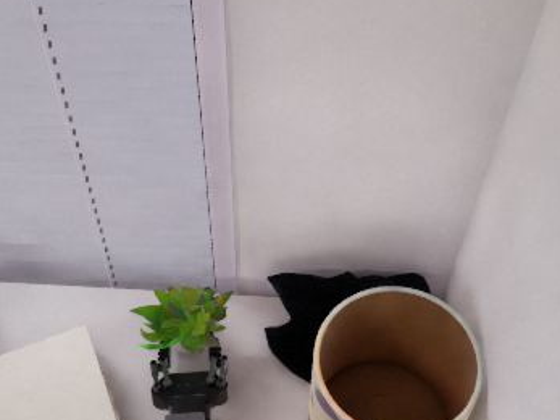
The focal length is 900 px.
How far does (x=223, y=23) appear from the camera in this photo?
2.706 feet

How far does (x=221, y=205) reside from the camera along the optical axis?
107.1 cm

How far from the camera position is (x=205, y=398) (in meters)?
1.06

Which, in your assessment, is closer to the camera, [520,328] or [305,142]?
[520,328]

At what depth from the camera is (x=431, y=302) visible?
3.356 feet

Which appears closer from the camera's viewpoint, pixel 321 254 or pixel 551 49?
pixel 551 49

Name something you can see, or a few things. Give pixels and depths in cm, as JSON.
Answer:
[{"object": "small green plant", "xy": [175, 320], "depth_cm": 110.3}, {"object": "cream patterned round bin", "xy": [418, 383], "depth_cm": 116.0}]

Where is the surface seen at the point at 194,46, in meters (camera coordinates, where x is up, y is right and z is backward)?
(0.155, -0.081, -0.851)

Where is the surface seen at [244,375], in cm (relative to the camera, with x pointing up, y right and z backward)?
(-21.4, -4.6, -116.5)

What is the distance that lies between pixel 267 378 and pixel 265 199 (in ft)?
0.82

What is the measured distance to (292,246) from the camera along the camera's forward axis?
115.0cm

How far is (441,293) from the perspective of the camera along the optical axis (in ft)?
4.07

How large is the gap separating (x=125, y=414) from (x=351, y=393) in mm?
287

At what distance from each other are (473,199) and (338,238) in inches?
6.90

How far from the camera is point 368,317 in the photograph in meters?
1.07

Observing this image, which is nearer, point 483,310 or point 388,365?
point 483,310

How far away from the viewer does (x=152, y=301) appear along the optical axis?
4.012 feet

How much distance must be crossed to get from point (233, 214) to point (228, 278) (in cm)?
15.8
